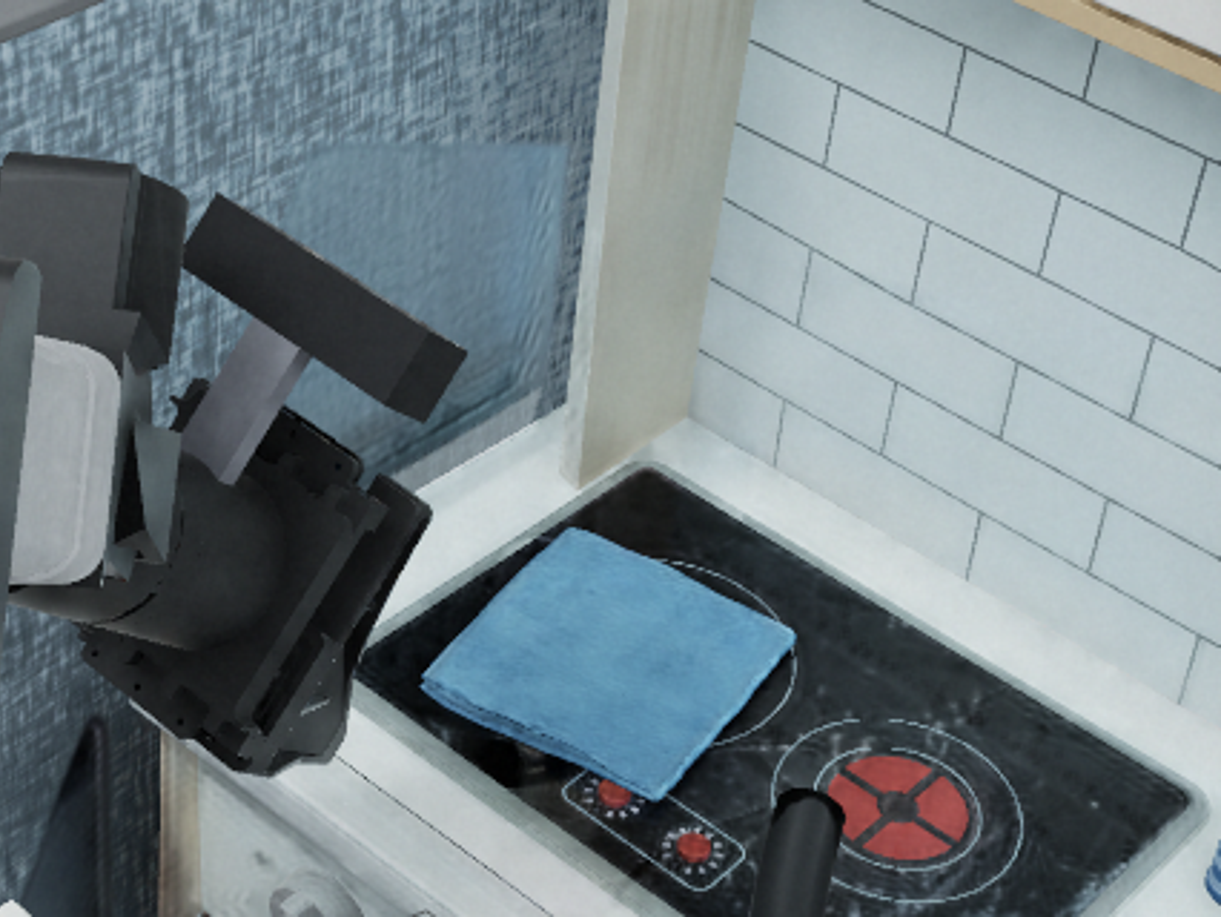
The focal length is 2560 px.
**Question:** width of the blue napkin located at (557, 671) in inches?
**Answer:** About 4.1 inches across.

